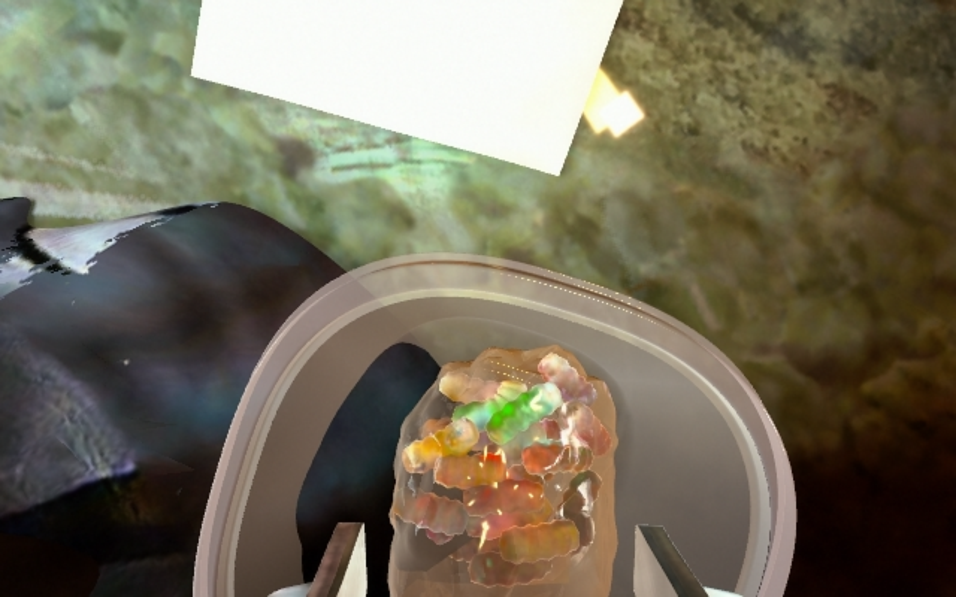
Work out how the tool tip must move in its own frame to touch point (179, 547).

Move the gripper 10.7 cm to the left, 1.2 cm down and 1.5 cm forward.

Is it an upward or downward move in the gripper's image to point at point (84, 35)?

Move the hand up.

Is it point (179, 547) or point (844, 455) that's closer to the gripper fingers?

That's point (179, 547).

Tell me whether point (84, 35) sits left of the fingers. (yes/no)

yes

